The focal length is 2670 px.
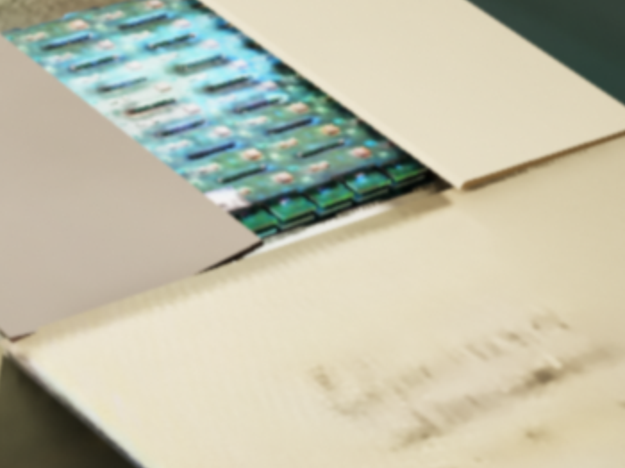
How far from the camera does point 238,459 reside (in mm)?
742

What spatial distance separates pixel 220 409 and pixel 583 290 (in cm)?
13.9

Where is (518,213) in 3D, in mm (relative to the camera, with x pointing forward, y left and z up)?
(873, -67, 7)

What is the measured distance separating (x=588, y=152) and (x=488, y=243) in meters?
0.08

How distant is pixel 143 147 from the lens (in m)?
0.87

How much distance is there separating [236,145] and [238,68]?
5.2 centimetres

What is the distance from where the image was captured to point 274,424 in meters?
0.76

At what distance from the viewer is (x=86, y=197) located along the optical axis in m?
0.84

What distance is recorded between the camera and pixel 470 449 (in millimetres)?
762

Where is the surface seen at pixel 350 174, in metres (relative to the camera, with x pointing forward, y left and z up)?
(0.901, -0.013, 0.020)

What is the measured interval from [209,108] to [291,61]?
3.4 cm

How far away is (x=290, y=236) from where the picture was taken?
88.0 cm

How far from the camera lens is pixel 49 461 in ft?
2.66

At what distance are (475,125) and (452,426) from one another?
0.17 m

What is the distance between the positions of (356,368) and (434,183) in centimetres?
14.8

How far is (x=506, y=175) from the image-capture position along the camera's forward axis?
2.931 ft

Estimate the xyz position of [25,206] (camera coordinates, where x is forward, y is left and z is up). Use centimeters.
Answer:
(83.1, 9.0, 0.9)

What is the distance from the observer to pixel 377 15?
3.161 ft
